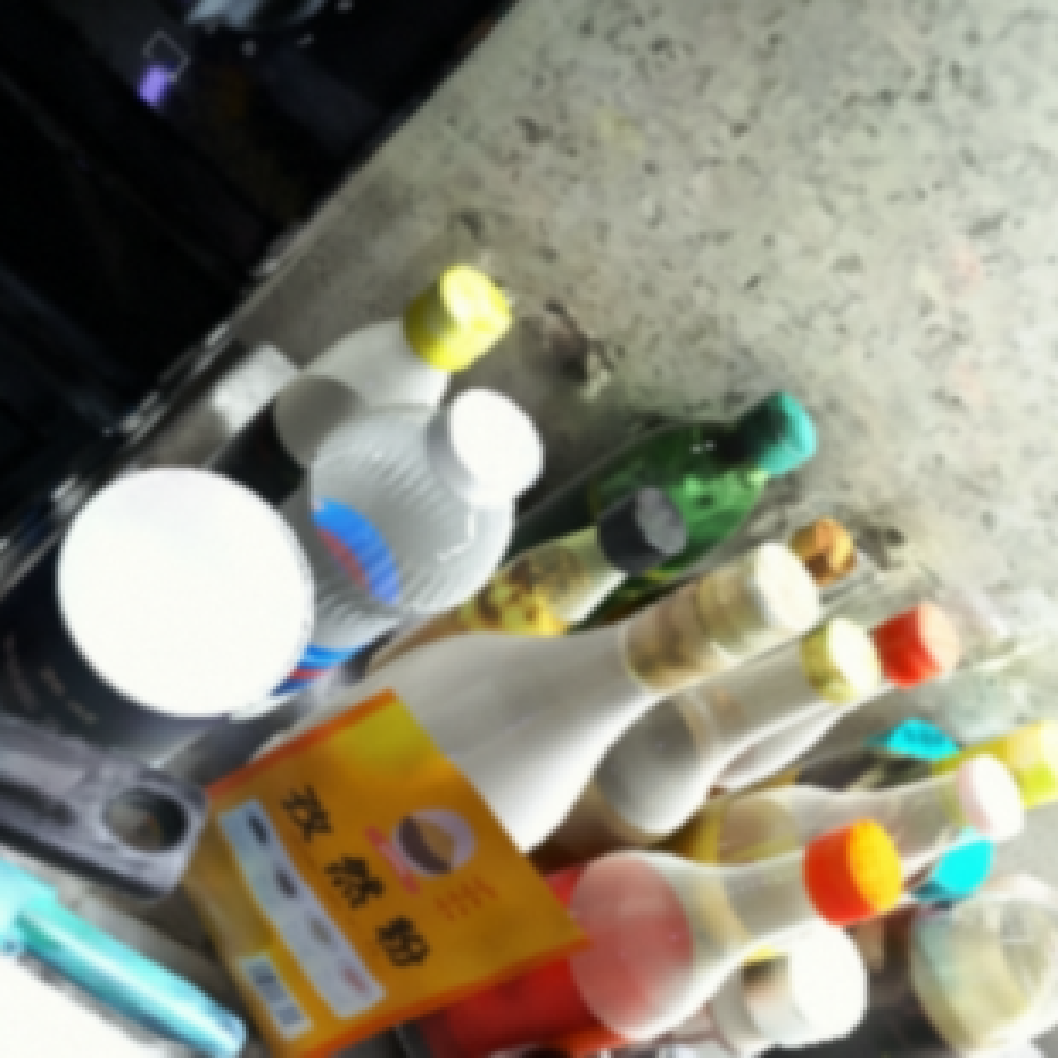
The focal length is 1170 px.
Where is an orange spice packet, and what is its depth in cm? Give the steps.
Pixel: (284, 875)
Edge pixels: (293, 738), (437, 1009)
Size in the image = √((437 − 293)² + (1009 − 738)²) = 307 px
True size ≈ 11.4 cm
Distance from the camera = focal length × true size / size in the image = 1170 × 11.4 / 307 = 43.4 cm
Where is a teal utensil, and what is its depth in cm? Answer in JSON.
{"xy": [162, 1005], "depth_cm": 43.3}
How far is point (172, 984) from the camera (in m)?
0.439
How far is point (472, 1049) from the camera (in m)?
0.471
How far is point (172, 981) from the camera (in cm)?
44.0
